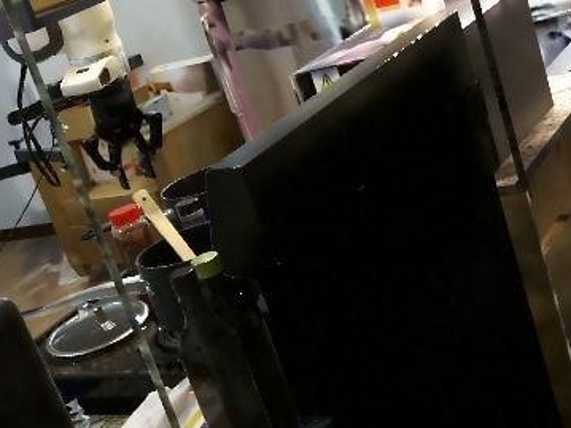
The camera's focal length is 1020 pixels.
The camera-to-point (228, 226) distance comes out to 1.26 meters.
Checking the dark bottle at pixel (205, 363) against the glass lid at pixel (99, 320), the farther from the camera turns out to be the glass lid.
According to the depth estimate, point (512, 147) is 1.89 meters from the camera.
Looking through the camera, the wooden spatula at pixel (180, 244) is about 1.62 meters away.
